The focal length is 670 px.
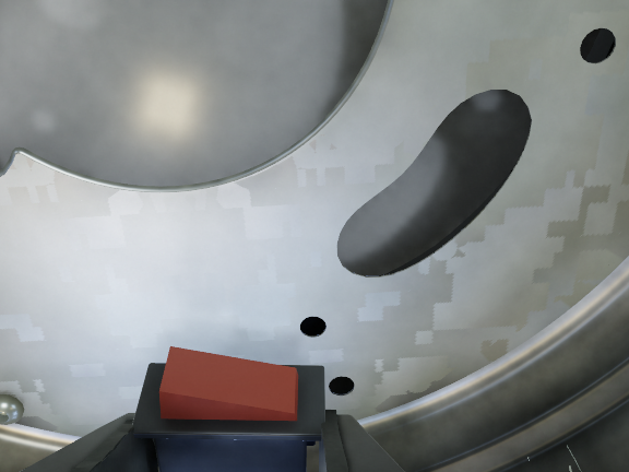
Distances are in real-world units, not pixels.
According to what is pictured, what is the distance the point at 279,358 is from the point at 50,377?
0.161ft

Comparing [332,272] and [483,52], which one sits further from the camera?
[332,272]

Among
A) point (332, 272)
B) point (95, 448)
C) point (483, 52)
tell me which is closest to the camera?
point (95, 448)

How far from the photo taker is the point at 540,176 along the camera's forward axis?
124 millimetres

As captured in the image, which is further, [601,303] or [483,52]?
[601,303]

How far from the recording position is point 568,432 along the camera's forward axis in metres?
0.137

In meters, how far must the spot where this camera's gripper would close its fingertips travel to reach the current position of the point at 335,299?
0.036

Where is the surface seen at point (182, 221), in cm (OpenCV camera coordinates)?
(-2.5, -0.3, 12.6)

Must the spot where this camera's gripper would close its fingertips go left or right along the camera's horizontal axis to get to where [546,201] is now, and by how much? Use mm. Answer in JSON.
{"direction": "right", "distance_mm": 56}

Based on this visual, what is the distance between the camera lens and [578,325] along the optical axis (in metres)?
0.140

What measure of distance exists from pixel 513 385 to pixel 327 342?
41 millimetres

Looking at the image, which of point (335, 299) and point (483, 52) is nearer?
point (483, 52)

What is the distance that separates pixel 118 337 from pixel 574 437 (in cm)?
9.5

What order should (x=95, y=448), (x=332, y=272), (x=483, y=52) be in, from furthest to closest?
(x=332, y=272)
(x=483, y=52)
(x=95, y=448)

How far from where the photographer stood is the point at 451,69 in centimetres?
11.3

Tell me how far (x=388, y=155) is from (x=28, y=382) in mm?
91

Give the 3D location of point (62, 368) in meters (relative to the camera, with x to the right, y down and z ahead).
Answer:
(-0.054, 0.028, 0.142)

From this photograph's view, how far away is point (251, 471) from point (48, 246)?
5.9cm

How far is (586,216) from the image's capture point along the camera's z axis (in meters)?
0.128

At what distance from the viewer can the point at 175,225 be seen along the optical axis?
126 mm

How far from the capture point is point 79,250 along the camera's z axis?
0.128 meters

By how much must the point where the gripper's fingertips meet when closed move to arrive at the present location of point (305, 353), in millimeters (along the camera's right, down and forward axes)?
(11, -10, 30)

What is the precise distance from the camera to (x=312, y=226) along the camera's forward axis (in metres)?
0.127

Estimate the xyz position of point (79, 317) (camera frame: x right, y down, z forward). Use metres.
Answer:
(-0.048, 0.017, 0.136)

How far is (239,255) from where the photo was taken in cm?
13.0

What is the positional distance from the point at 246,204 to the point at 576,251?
0.065m

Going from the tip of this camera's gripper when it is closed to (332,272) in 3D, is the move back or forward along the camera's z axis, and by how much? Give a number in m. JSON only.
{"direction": "forward", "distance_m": 0.020}
